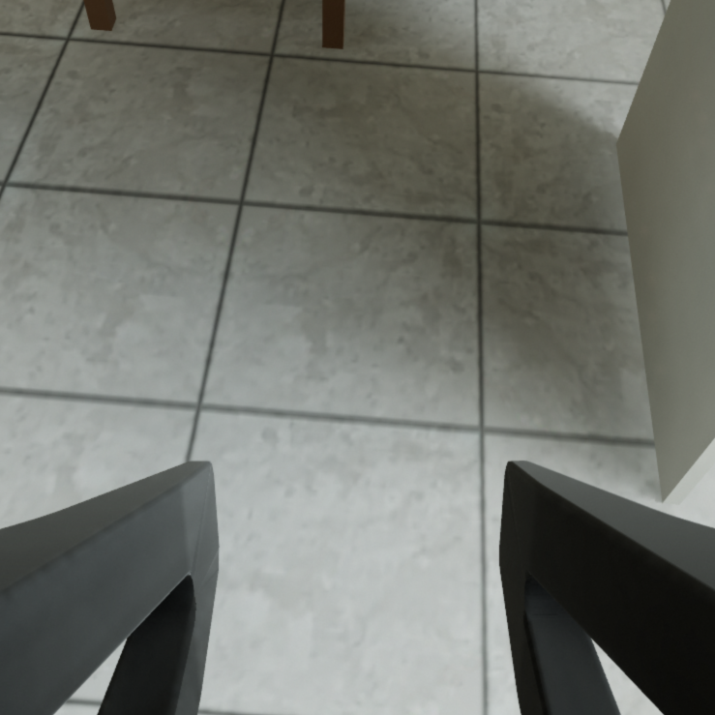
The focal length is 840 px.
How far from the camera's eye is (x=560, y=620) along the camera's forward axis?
0.284 ft

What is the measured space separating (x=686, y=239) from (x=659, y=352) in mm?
130

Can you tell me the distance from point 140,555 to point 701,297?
2.762ft

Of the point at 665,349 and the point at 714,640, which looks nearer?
the point at 714,640

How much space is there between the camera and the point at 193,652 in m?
0.087

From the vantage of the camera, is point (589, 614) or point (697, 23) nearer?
point (589, 614)

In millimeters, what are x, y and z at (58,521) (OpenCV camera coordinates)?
(-23, 12, 64)

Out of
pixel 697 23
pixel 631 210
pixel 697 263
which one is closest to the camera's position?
pixel 697 263

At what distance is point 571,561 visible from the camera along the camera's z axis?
0.070 metres

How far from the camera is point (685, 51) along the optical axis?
37.03 inches

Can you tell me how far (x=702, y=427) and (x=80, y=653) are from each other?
2.683 feet

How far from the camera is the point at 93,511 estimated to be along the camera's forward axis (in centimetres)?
6.7

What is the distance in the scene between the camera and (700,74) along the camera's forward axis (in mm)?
886

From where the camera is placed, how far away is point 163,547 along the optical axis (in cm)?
7.5

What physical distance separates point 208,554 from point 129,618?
29 millimetres

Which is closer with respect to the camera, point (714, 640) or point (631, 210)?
point (714, 640)

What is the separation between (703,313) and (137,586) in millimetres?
833

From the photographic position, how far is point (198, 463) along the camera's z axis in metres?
0.094

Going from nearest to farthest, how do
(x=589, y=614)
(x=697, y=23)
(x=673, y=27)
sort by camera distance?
(x=589, y=614) < (x=697, y=23) < (x=673, y=27)

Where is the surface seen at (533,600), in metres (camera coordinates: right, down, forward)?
(0.018, 0.025, 0.087)

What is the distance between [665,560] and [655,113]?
1081 millimetres

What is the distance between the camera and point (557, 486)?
0.079 meters

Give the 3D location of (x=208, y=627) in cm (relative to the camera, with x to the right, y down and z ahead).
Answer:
(-1.7, 3.0, 9.5)
